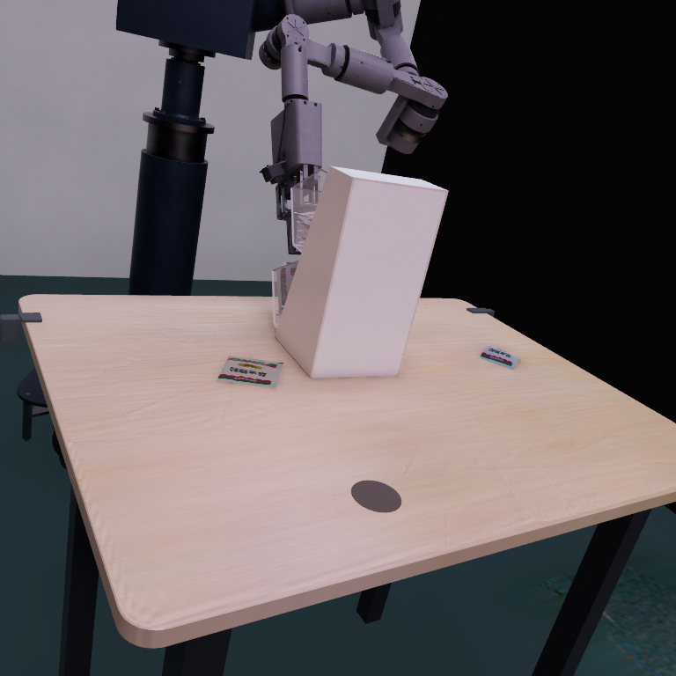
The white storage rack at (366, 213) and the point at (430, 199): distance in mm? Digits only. 88
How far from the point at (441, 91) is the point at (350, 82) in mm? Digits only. 180
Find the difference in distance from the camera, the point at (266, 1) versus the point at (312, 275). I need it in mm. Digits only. 566
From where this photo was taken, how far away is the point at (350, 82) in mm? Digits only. 1072
